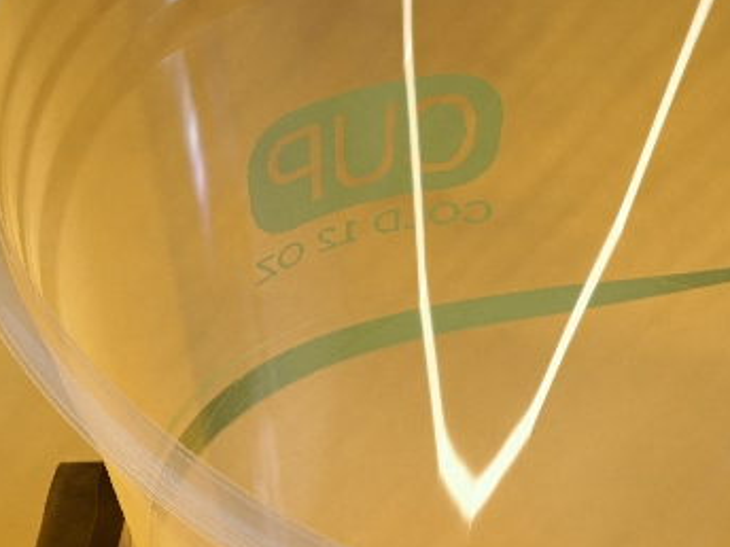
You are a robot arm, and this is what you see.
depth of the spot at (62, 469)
6.1 inches
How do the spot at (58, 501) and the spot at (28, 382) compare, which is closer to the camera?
the spot at (58, 501)
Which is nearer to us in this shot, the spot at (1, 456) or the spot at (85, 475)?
the spot at (85, 475)
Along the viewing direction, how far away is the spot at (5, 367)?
7.7 inches
